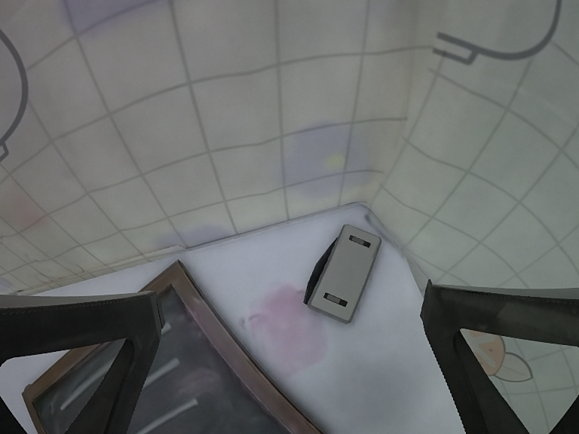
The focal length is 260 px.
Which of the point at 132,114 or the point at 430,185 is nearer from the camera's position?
the point at 132,114

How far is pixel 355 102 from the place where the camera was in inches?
8.38

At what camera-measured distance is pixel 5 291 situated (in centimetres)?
27.6

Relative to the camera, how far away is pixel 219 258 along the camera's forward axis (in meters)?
0.319

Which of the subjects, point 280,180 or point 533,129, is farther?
point 280,180

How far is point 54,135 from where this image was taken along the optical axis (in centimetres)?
15.3

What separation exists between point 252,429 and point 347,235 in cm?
24.6

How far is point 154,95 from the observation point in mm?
164

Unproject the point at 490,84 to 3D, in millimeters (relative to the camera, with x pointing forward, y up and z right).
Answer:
(132, 96, 146)

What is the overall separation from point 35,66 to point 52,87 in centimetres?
2.4

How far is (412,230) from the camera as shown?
287 millimetres

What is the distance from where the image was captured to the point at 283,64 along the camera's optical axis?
6.65 inches

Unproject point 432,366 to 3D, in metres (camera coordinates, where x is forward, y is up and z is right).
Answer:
(0.241, -0.176, 0.168)

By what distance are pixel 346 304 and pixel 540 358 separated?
1.003 ft

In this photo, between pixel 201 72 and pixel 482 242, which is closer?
pixel 201 72

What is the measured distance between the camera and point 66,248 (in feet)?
0.836

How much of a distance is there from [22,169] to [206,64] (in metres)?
0.201
